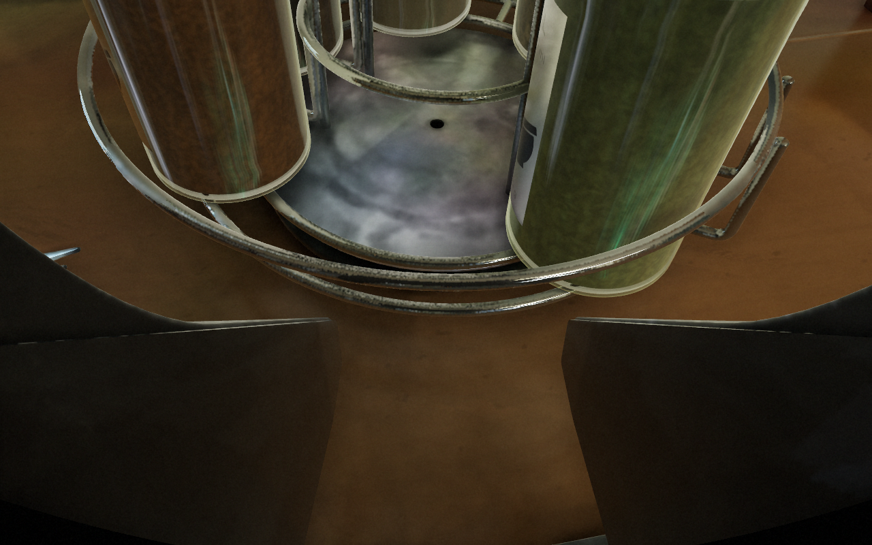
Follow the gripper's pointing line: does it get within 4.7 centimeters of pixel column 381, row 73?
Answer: yes
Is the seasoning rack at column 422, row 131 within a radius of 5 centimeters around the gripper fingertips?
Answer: no
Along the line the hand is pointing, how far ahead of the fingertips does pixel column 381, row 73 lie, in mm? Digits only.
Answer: 123
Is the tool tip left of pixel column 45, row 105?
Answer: no
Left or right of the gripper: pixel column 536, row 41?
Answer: right
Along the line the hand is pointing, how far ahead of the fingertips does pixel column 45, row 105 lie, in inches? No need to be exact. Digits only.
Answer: 5
